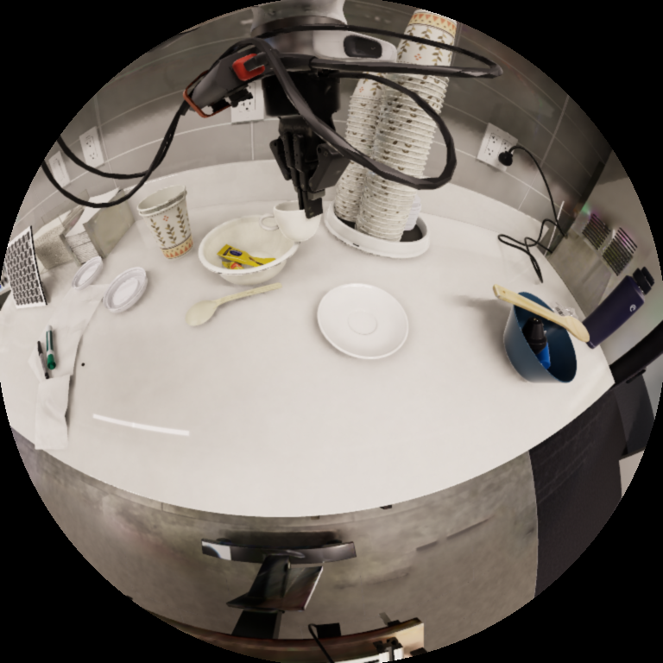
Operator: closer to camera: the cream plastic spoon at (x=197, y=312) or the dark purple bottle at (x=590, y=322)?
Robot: the cream plastic spoon
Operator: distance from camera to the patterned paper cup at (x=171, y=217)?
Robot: 27.2 cm
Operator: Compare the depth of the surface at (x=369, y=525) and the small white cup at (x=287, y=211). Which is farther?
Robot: the surface at (x=369, y=525)
